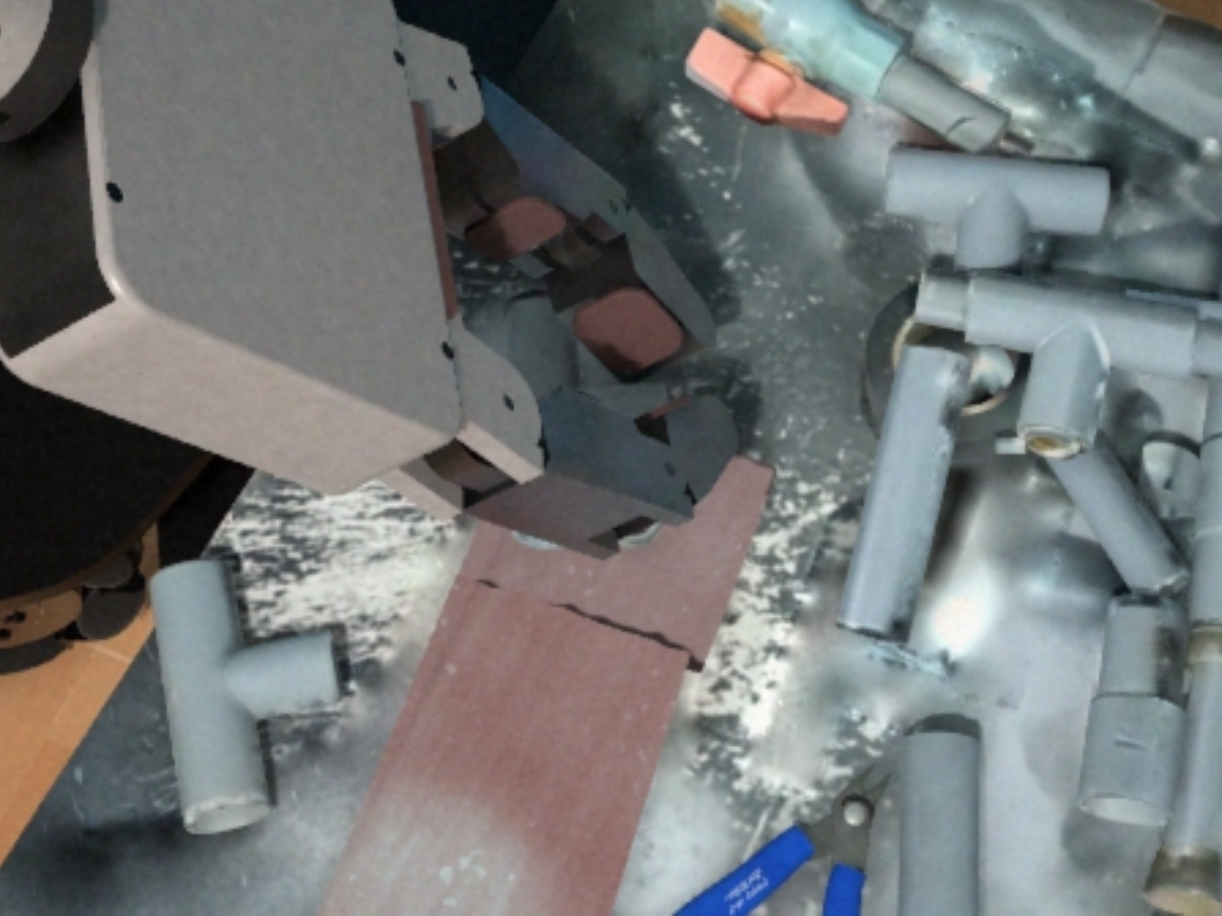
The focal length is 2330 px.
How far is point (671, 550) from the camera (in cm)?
81.0
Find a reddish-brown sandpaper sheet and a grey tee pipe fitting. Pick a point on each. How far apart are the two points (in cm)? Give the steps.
Reddish-brown sandpaper sheet: pixel (490, 715), depth ≈ 77.9 cm
Grey tee pipe fitting: pixel (239, 687), depth ≈ 75.8 cm
Offset across the image ≈ 8.0 cm
Depth offset = 77.9 − 75.8 = 2.1 cm
Straight-line distance = √(offset across the image² + depth offset²) = √(8.0² + 2.1²) = 8.3 cm
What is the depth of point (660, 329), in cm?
75.9
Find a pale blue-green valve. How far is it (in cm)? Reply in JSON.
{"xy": [807, 12], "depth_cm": 87.9}
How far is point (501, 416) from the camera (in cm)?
63.2
